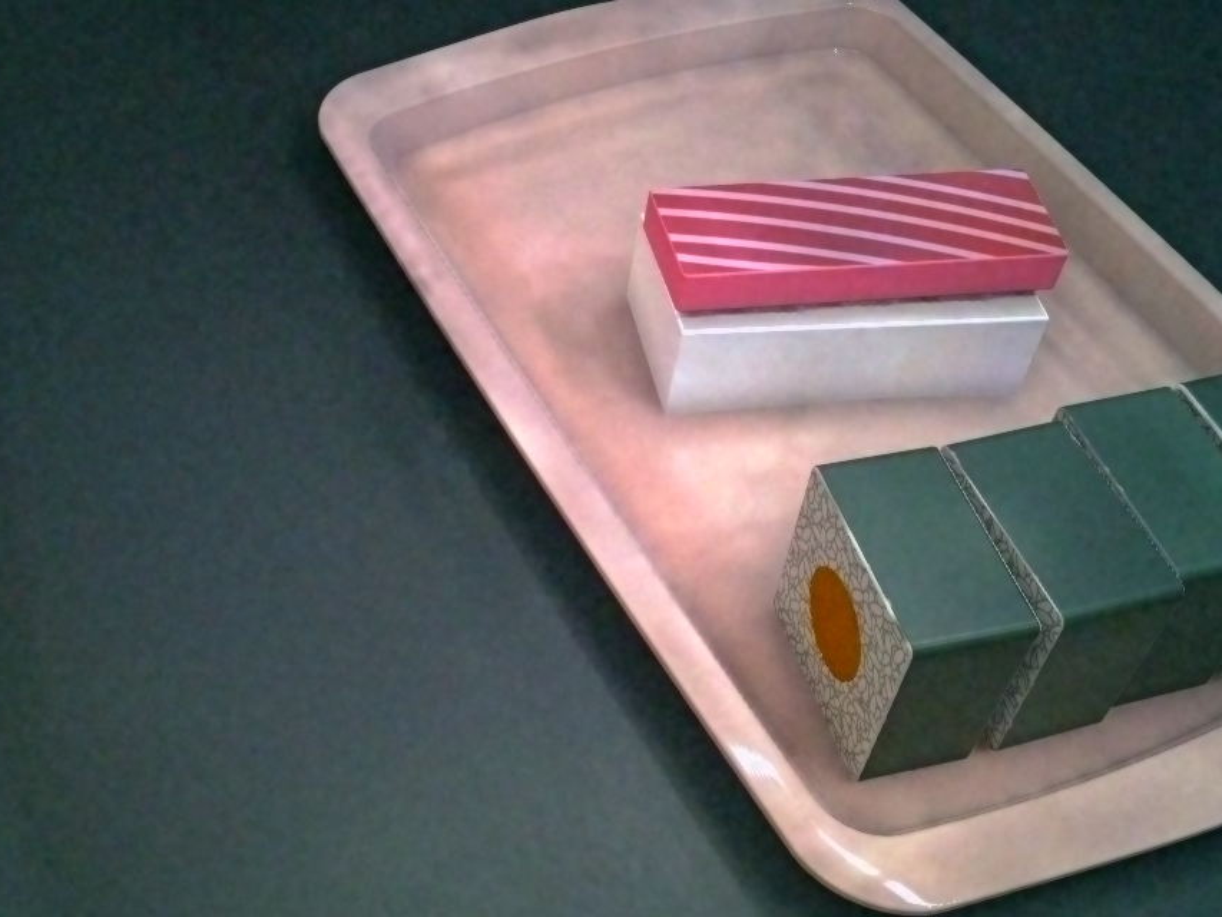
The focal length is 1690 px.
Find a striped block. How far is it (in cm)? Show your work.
Pixel: (944, 224)
Endpoints: (652, 251), (1055, 228)
Apparent span = √((1055 - 652)² + (251 - 228)²) = 404 px
Actual span ≈ 7.6 cm
Depth = focal length × actual span / apparent span = 1690 × 7.6 / 404 = 31.8 cm
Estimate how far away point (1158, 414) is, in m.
0.280
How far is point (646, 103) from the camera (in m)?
0.389
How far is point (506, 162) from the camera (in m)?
0.370
